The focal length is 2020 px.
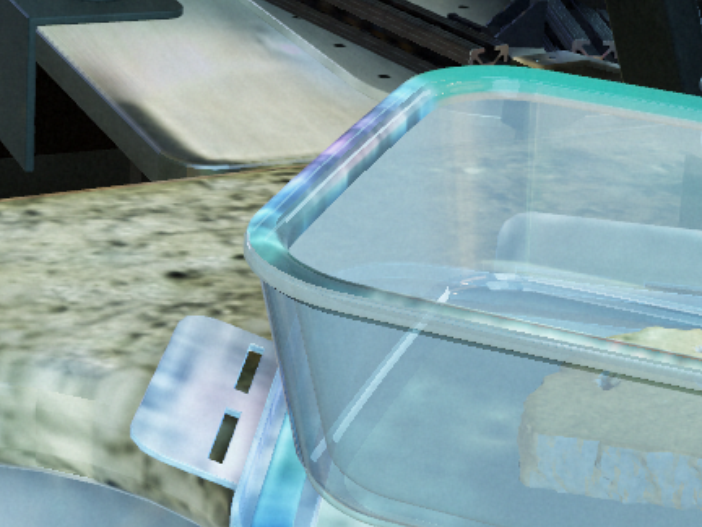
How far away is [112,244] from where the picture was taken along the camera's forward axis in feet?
1.914

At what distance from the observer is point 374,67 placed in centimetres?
99.8

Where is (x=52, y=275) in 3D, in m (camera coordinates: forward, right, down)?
(0.561, -0.082, 0.003)

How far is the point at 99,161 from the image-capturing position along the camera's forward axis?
1.776 m

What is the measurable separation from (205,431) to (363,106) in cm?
50.9

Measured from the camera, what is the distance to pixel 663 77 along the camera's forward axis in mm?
563

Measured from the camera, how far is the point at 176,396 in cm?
47.7

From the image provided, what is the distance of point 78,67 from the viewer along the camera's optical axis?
38.70 inches

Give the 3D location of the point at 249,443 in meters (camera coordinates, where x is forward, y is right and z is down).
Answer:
(0.471, -0.023, 0.042)

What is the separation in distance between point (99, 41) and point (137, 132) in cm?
12.6

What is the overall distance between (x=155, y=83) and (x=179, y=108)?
0.035 metres

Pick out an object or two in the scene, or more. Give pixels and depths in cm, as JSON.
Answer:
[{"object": "clear glass food container", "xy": [589, 218], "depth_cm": 53.0}]

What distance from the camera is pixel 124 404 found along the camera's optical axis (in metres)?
0.503

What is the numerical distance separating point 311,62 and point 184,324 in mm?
522

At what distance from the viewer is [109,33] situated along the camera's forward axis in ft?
3.397
